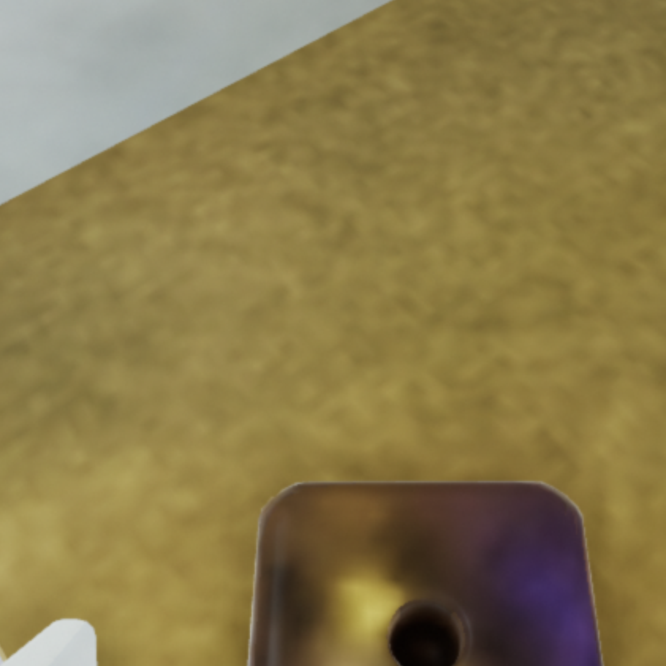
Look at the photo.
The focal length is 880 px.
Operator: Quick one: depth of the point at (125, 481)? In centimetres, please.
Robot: 14
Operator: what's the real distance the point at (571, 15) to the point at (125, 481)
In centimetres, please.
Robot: 14
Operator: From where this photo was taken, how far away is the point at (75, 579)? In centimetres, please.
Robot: 13
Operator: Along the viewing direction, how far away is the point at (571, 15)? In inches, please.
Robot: 8
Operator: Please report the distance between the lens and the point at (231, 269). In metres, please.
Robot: 0.16
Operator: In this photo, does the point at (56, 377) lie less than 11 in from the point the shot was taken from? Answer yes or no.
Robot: yes
